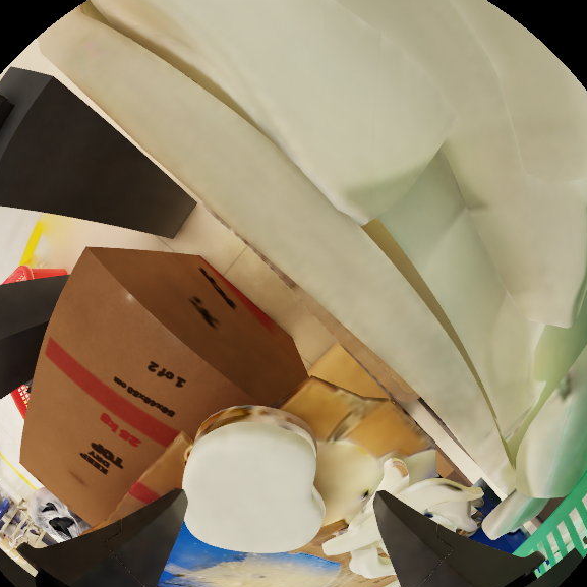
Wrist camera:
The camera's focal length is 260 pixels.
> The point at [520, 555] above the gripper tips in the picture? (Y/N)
N
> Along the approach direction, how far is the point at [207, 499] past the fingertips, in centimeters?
approximately 4.2 centimeters
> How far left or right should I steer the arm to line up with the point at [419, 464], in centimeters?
right by 13.2 centimeters
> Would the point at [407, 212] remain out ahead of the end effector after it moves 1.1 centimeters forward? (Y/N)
Y
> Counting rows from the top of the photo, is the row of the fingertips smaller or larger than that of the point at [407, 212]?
larger
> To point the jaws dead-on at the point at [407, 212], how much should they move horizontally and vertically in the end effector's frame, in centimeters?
right by 5.2 centimeters, up by 12.2 centimeters
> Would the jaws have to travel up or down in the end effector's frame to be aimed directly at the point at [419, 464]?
down
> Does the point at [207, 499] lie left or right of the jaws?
left
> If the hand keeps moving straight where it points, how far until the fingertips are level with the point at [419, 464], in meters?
approximately 0.094 meters
